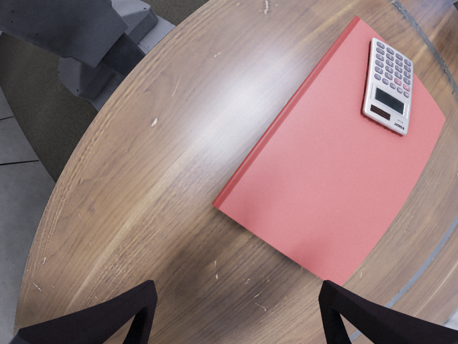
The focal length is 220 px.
Question: Do we move right or left to line up with the calculator?
A) right
B) left
Answer: A) right

Question: Given the wrist camera frame, should the end effector be moved up or down to point directly at the calculator?
A) down
B) up
Answer: B) up

Question: In this image, how far are the gripper's fingertips from the point at (x=199, y=124)?
A) 7.4 centimeters
B) 15.7 centimeters
C) 33.3 centimeters
D) 70.4 centimeters
Answer: B) 15.7 centimeters

